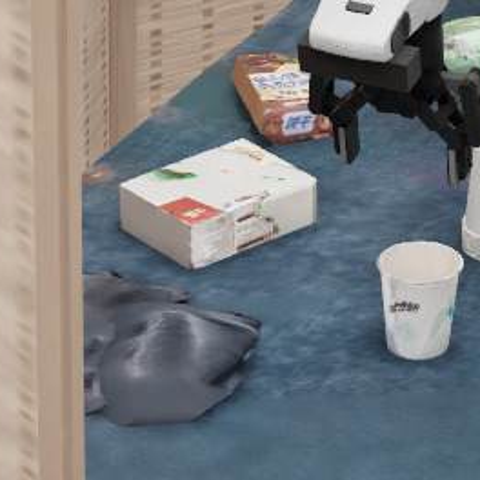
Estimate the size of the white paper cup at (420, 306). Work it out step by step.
Actual span ~ 10.2 cm
Endpoints: (420, 242), (420, 359)
Apparent span = 359 - 242 = 117 px
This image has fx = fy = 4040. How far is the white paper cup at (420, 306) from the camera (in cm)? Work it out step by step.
Distance from the camera = focal length * actual span / apparent span = 4040 * 10.2 / 117 = 352.2 cm
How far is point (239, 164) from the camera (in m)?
3.690
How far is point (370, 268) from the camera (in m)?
3.616
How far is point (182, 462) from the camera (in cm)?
332.7
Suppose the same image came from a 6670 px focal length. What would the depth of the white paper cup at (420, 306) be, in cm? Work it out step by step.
Distance from the camera = focal length * actual span / apparent span = 6670 * 10.2 / 117 = 581.5 cm
